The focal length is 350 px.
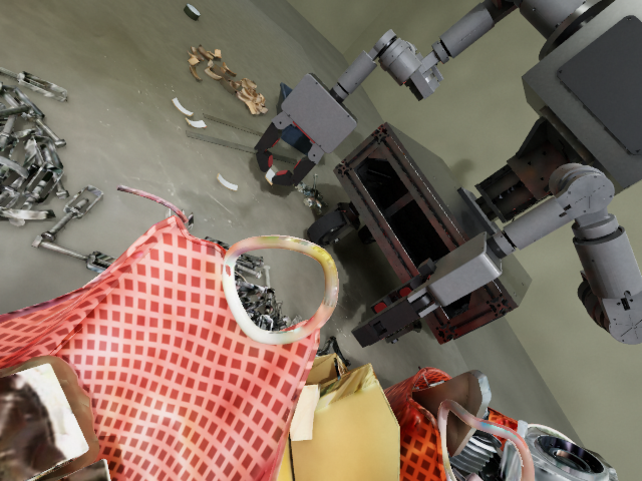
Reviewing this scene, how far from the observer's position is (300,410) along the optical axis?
17.88 inches

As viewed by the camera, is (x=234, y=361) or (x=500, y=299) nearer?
(x=234, y=361)

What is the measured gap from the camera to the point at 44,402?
0.304m

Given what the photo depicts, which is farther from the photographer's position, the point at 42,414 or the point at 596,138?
the point at 596,138

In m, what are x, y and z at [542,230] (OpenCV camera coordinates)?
(0.357, -0.015, 0.569)

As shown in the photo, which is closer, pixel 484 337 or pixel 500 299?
pixel 500 299

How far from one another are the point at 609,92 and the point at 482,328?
1.415 meters

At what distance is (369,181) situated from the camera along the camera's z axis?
104.0 centimetres

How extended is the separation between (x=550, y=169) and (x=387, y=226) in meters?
0.482

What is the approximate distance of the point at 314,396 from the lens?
0.475m

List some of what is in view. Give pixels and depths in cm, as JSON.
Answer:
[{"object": "clamp", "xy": [29, 82], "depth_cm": 67.4}]

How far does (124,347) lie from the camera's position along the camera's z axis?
37.9 centimetres

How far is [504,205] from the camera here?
1.063 meters

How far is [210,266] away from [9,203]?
0.392 meters

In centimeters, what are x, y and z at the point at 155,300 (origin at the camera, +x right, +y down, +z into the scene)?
(-17.2, 6.2, 36.8)

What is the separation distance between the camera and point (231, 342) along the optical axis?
337 millimetres

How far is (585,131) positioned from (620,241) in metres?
0.279

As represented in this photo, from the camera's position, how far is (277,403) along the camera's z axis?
0.981 feet
